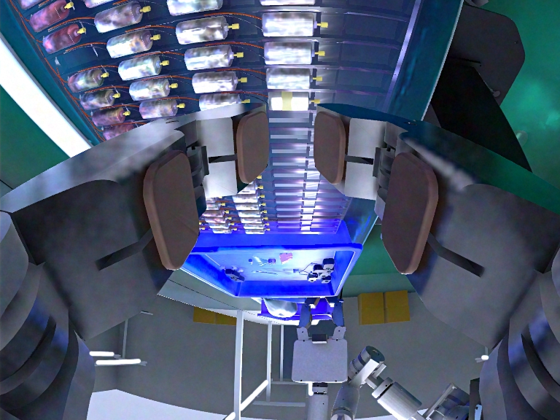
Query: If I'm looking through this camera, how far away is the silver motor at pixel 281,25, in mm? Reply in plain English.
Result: The silver motor at pixel 281,25 is at a depth of 102 mm.
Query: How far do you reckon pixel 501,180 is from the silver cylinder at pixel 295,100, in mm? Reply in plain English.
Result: Going straight from pixel 501,180 to the silver cylinder at pixel 295,100 covers 123 mm.
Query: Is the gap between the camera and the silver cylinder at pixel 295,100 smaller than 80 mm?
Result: No.
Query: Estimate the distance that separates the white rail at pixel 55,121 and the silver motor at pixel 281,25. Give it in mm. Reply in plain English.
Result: The distance separating the white rail at pixel 55,121 and the silver motor at pixel 281,25 is roughly 220 mm.
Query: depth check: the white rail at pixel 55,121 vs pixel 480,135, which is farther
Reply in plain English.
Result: Between the white rail at pixel 55,121 and pixel 480,135, the greater distance from the camera belongs to pixel 480,135.
